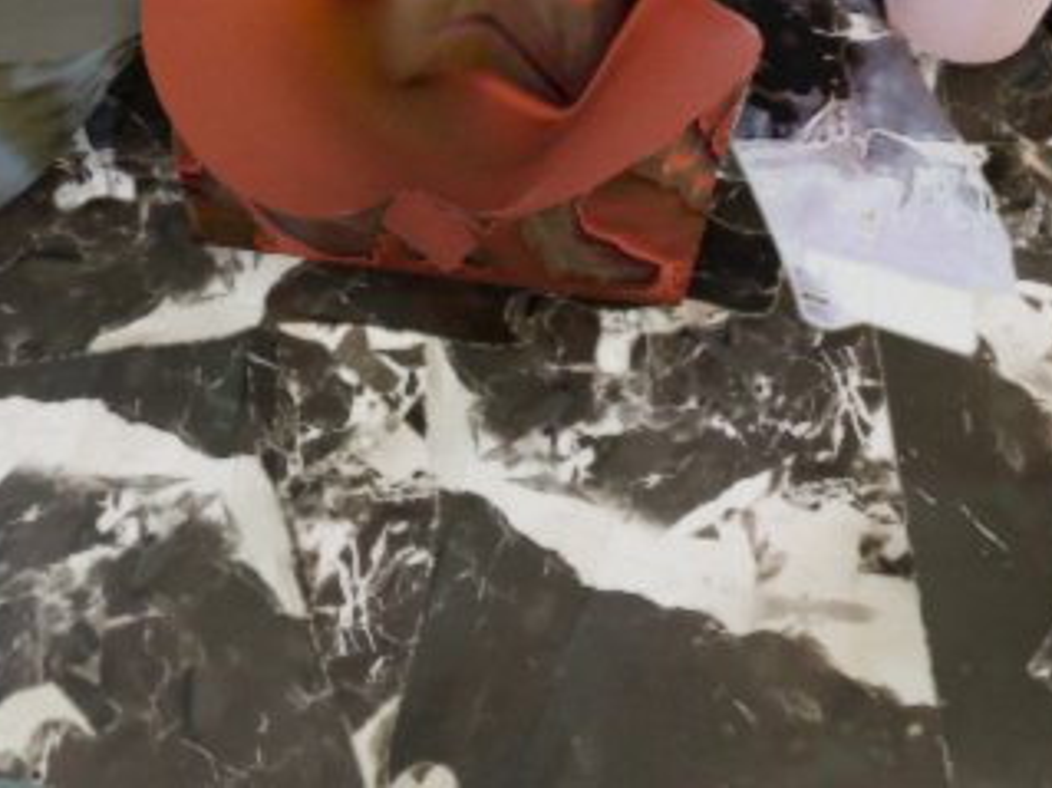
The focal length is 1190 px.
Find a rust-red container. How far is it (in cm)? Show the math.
Position in the image: (549, 173)
Opposite edges: (142, 43), (738, 121)
Size in the image = √((738 - 142)² + (121 - 43)²) = 601 px
True size ≈ 21.9 cm
Depth = focal length · true size / size in the image = 1190 · 21.9 / 601 = 43.4 cm
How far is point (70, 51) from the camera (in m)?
0.441
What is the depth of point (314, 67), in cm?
45.5
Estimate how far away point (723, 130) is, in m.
0.443
